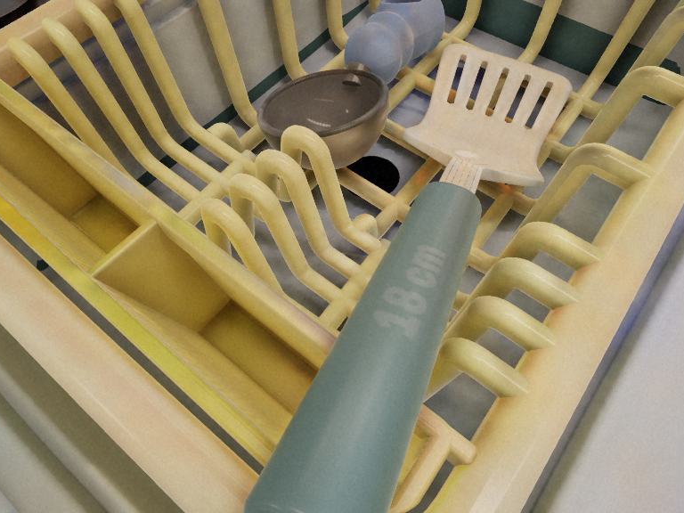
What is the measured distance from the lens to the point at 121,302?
0.070 meters

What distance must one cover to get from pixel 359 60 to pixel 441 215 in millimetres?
90

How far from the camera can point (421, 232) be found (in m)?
0.068

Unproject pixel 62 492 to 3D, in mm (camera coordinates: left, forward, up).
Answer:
(37, 62, -31)

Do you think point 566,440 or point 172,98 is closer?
point 566,440

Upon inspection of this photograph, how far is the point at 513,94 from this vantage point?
0.151 m

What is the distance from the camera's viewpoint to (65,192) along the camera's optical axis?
119 millimetres

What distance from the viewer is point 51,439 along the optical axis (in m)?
0.072

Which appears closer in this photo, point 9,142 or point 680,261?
point 680,261

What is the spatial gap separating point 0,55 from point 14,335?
64 mm

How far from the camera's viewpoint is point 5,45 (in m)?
0.097

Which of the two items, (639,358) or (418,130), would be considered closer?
(639,358)

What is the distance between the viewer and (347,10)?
182 mm

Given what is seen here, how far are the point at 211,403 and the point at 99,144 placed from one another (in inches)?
3.41

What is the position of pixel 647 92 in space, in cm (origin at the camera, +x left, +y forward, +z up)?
(-6.1, 9.2, 3.3)

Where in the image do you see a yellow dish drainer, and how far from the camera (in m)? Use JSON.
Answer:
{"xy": [52, 200], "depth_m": 0.117}

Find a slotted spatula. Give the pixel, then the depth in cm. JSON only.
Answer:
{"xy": [362, 442], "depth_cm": 4.2}

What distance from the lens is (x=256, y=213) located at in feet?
0.404

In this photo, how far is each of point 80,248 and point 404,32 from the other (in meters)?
0.114
